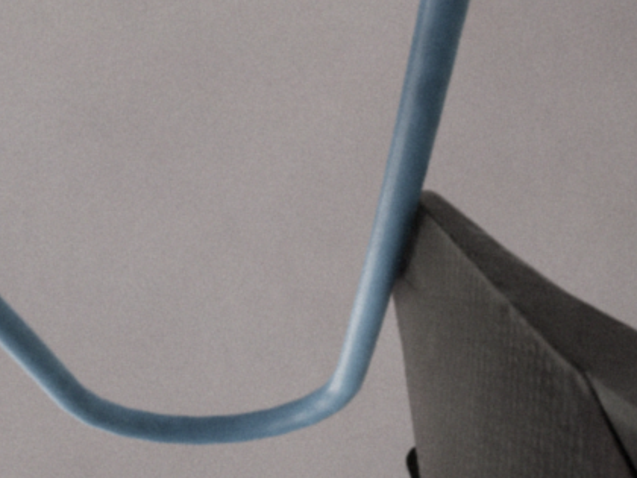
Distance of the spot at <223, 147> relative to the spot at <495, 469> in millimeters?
The vector from the spot at <495, 469> to the spot at <223, 147> has a length of 764 mm.
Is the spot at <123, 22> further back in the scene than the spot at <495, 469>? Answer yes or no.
yes
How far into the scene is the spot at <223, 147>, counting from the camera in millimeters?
Looking through the camera, the spot at <223, 147> is about 871 mm away.
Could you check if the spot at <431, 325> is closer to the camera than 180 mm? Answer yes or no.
yes
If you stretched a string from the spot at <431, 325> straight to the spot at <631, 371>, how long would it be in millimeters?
The real-world distance between the spot at <431, 325> and the spot at <631, 371> is approximately 44 mm.
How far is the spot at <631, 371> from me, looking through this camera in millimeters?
The range from the camera to the spot at <631, 371> is 95 mm.
